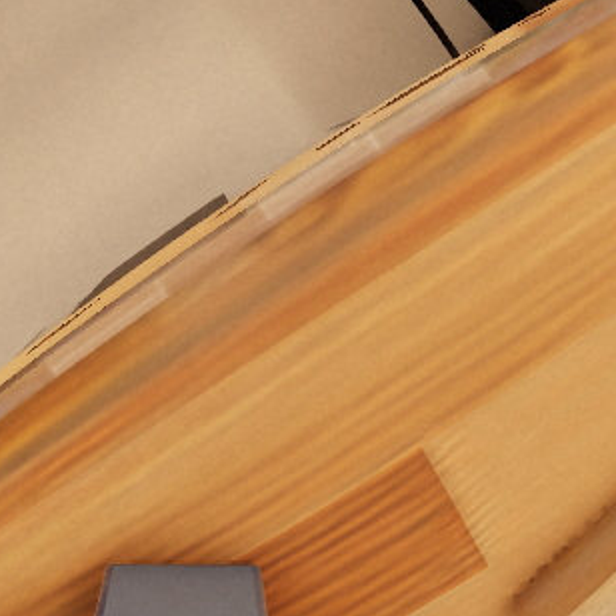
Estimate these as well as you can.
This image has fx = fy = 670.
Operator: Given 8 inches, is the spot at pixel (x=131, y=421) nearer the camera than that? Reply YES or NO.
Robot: YES.
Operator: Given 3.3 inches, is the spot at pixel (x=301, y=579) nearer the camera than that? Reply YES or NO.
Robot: NO.
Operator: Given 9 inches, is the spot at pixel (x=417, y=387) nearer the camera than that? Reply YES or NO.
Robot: YES.
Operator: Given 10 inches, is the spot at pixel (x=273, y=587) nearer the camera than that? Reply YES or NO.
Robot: YES.
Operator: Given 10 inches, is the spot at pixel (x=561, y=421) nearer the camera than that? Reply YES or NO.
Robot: YES.
